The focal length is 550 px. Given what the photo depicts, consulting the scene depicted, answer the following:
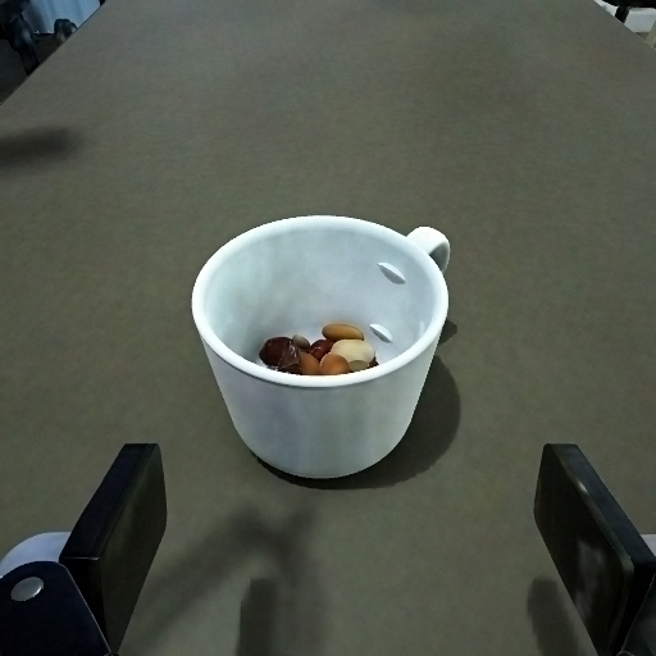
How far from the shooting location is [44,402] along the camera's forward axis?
0.828ft

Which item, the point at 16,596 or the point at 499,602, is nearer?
the point at 16,596

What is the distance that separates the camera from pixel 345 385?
0.542 feet

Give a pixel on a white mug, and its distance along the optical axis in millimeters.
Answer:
(231, 303), 224 millimeters

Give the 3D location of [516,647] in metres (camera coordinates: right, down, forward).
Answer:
(0.062, 0.104, 0.180)

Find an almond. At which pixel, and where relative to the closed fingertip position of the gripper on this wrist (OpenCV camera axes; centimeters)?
[337,332], offset (0.0, -2.7, 11.1)

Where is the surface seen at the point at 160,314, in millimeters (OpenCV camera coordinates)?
(-89, -7, 295)

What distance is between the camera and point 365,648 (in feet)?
0.591

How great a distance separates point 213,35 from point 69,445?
1.790ft

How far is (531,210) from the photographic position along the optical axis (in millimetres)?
365

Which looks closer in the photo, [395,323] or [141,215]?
[395,323]

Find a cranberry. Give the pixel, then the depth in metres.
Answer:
(270, 352), 0.248 metres

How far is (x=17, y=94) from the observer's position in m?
0.507

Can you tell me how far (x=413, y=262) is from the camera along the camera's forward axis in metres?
0.213

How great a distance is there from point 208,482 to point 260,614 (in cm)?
5.6

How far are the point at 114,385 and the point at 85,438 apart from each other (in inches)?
1.19

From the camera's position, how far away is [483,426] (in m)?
0.243

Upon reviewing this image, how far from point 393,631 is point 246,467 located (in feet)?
0.274

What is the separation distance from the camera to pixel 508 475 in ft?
0.739

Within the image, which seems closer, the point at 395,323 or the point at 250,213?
the point at 395,323
